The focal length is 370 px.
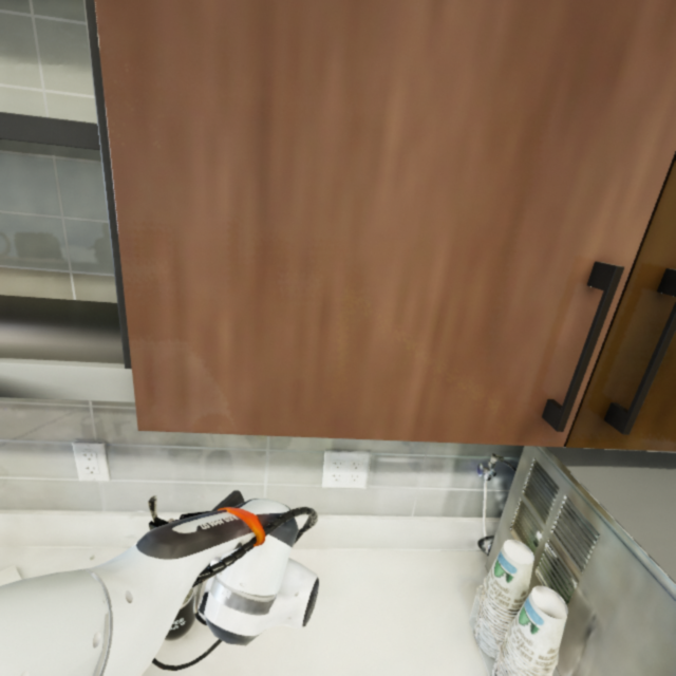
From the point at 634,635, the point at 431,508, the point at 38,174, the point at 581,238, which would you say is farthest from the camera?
the point at 431,508

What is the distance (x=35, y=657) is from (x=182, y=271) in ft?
1.119

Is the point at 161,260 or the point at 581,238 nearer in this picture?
the point at 161,260

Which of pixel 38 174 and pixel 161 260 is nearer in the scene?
pixel 161 260

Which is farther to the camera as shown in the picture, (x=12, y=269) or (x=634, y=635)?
(x=12, y=269)

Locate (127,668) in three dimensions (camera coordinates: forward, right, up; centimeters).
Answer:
(32.5, -18.3, -28.6)

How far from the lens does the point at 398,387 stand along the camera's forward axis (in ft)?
1.617

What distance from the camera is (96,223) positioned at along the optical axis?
716mm

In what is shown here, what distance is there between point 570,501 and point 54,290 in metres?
1.116

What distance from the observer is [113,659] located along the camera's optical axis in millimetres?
312

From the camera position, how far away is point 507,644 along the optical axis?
2.373ft

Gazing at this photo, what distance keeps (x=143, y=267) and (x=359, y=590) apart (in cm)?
92.6

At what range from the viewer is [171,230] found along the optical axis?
15.81 inches

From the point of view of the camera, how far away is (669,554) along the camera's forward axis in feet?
1.909

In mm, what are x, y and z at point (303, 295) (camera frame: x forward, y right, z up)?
(438, -40, 50)

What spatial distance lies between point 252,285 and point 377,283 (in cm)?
14.4

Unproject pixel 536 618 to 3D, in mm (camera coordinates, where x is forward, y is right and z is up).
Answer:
(666, 352, -498)

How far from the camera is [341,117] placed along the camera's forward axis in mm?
376

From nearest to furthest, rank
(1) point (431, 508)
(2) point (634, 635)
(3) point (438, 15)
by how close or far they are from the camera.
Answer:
(3) point (438, 15) < (2) point (634, 635) < (1) point (431, 508)

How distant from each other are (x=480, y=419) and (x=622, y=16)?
0.461 meters

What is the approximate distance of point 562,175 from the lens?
16.25 inches

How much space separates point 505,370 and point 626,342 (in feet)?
0.540

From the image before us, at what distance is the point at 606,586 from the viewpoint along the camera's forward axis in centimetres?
64.7
